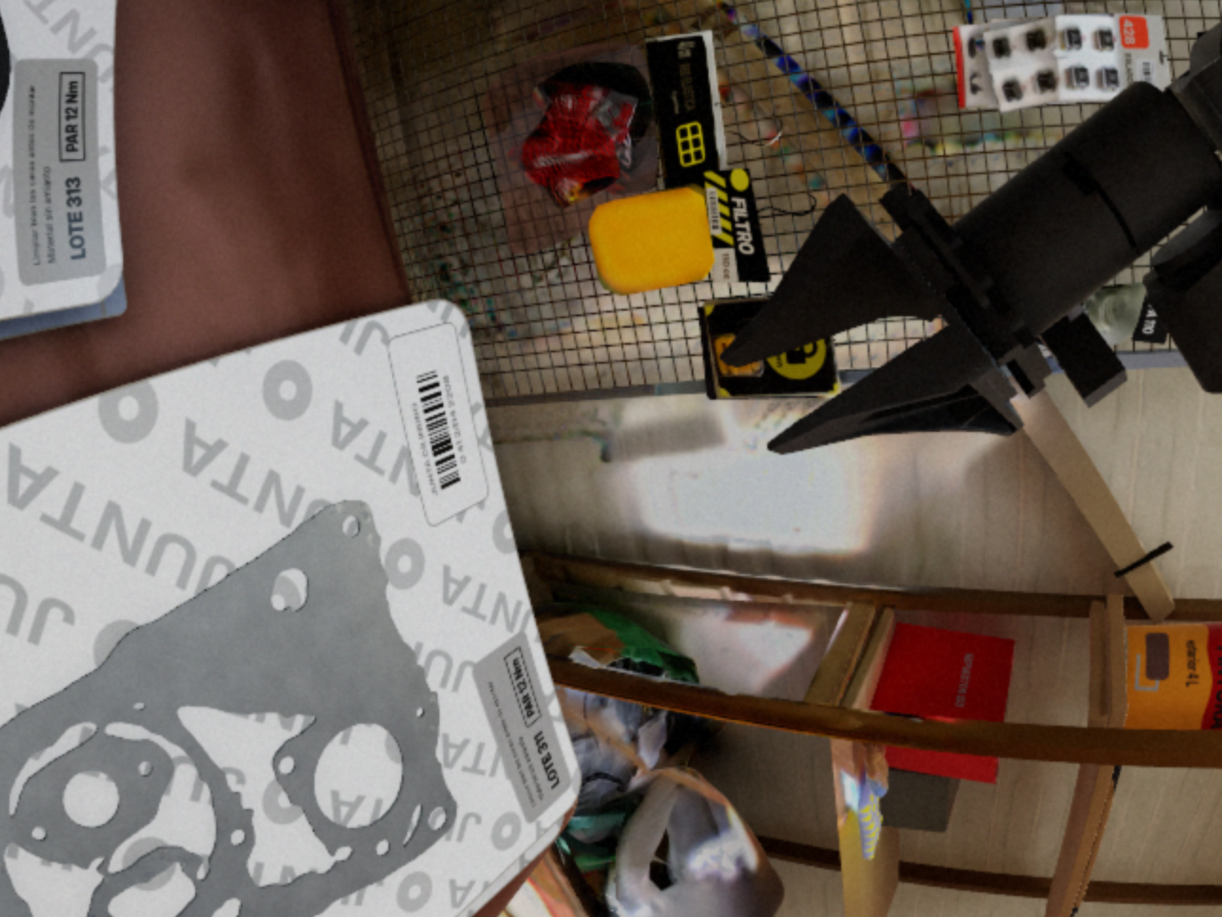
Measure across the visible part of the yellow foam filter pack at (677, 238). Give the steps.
Actual size ≈ 12.6 cm
Edge pixels: (673, 187), (682, 283)
Size in pixels = √((682 - 673)² + (283 - 187)²) = 96 px
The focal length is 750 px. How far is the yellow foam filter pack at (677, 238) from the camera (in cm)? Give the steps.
Depth = focal length × actual size / size in pixels = 750 × 12.6 / 96 = 98.4 cm
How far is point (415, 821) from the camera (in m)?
0.251
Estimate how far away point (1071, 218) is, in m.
0.240
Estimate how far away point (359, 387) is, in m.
0.238
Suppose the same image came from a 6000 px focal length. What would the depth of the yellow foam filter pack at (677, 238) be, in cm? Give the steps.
Depth = focal length × actual size / size in pixels = 6000 × 12.6 / 96 = 787.5 cm
